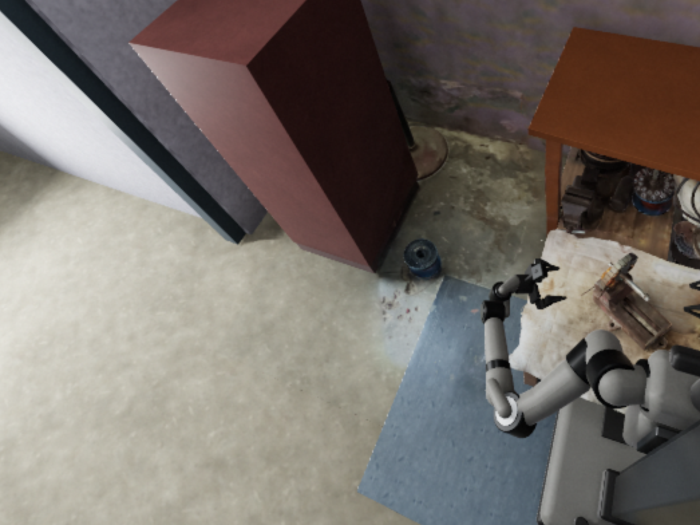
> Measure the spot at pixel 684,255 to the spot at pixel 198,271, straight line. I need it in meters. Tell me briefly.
That's roughly 2.19 metres.
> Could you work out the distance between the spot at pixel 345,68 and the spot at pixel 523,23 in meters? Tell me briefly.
It's about 0.75 metres.
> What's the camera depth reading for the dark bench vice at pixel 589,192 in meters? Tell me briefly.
It's roughly 1.63 metres from the lens.
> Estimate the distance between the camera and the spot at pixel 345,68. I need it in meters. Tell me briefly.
The depth is 1.54 metres.
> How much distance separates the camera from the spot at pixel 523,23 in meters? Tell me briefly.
That's 1.64 metres.
